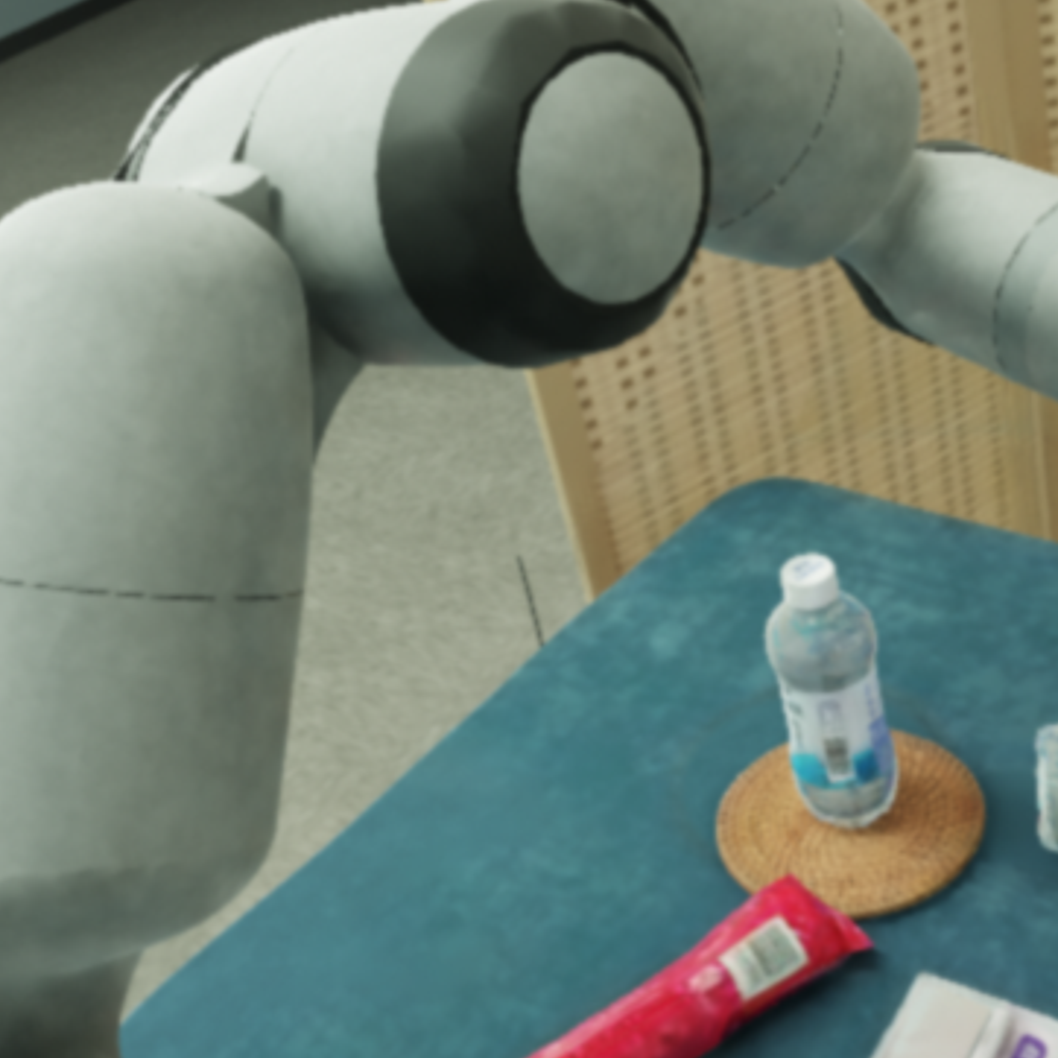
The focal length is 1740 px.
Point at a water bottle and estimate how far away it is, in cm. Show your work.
Pixel: (813, 679)
Edges: (786, 719), (881, 703)
Size in the image = √((881 − 786)² + (719 − 703)²) = 96 px
True size ≈ 5.5 cm
Distance from the camera = focal length × true size ÷ size in the image = 1740 × 5.5 ÷ 96 = 99.7 cm
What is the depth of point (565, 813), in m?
1.104
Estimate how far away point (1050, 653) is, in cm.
113.1
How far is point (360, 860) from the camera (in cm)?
111.0
